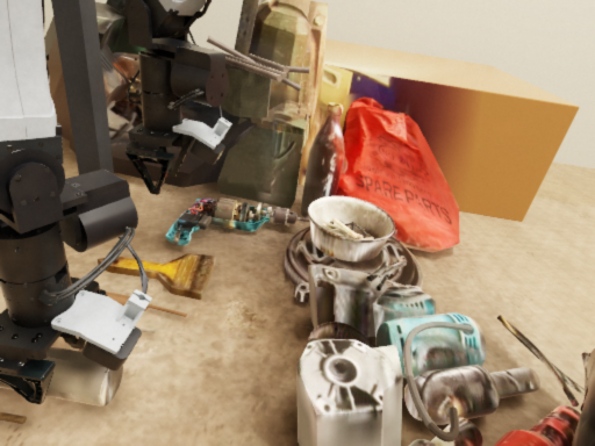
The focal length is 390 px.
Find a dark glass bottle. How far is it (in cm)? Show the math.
Position in the image: (324, 164)
Edges: (308, 158), (342, 164)
Size in pixels = √((342 - 308)² + (164 - 158)²) = 35 px
Physical size ≈ 7.4 cm
Depth = focal length × physical size / size in pixels = 390 × 7.4 / 35 = 82.5 cm
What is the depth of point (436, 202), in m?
0.861
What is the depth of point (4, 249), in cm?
33.2
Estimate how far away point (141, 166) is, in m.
0.598
